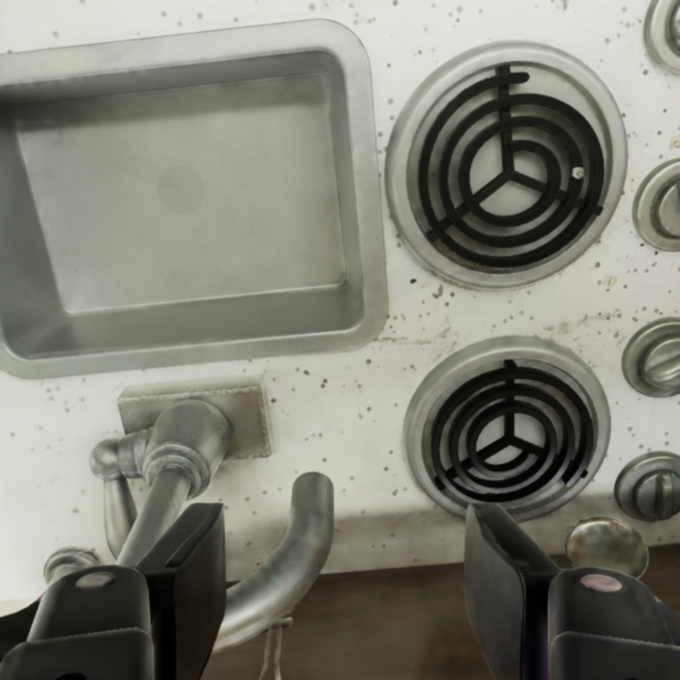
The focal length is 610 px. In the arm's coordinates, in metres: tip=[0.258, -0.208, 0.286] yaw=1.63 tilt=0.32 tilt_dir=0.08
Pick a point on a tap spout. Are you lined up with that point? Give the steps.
Tap spout: pixel (277, 574)
Going straight down, the gripper lands at: (339, 241)
Gap right in the picture: about -0.024 m
Gap up in the picture: about -0.076 m
Picture right, in the arm's axes = (cos(yaw), sin(yaw)) = (cos(1.63), sin(1.63)) = (-0.059, 0.998)
Picture up, in the arm's axes = (-sin(yaw), cos(yaw)) = (-0.998, -0.059)
Move = gap right * picture right + gap up * picture up = -0.024 * (-0.059, 0.998) + (-0.076) * (-0.998, -0.059) = (0.077, -0.019) m
Target = tip + move = (0.258, -0.208) + (0.077, -0.019) = (0.335, -0.227) m
Length of the move = sqrt(0.077^2 + (-0.019)^2) = 0.079 m
Lined up (within 0.02 m)? 0.079 >= 0.02, so no
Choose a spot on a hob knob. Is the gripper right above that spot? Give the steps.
Hob knob: pixel (658, 503)
Going straight down, the gripper lands at: (339, 241)
Gap right in the picture: about 0.211 m
Gap up in the picture: about -0.159 m
Picture right, in the arm's axes = (cos(yaw), sin(yaw)) = (cos(1.63), sin(1.63)) = (-0.059, 0.998)
Picture up, in the arm's axes = (-sin(yaw), cos(yaw)) = (-0.998, -0.059)
Move = gap right * picture right + gap up * picture up = 0.211 * (-0.059, 0.998) + (-0.159) * (-0.998, -0.059) = (0.146, 0.220) m
Target = tip + move = (0.258, -0.208) + (0.146, 0.220) = (0.404, 0.012) m
Length of the move = sqrt(0.146^2 + 0.220^2) = 0.264 m
Lined up (within 0.02 m)? 0.264 >= 0.02, so no
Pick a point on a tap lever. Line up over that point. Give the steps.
Tap lever: pixel (118, 525)
Going straight down, the gripper lands at: (339, 241)
Gap right in the picture: about -0.131 m
Gap up in the picture: about -0.144 m
Picture right, in the arm's axes = (cos(yaw), sin(yaw)) = (cos(1.63), sin(1.63)) = (-0.059, 0.998)
Picture up, in the arm's axes = (-sin(yaw), cos(yaw)) = (-0.998, -0.059)
Move = gap right * picture right + gap up * picture up = -0.131 * (-0.059, 0.998) + (-0.144) * (-0.998, -0.059) = (0.151, -0.122) m
Target = tip + move = (0.258, -0.208) + (0.151, -0.122) = (0.409, -0.330) m
Length of the move = sqrt(0.151^2 + (-0.122)^2) = 0.194 m
Lined up before moving (within 0.02 m)? 0.194 >= 0.02, so no
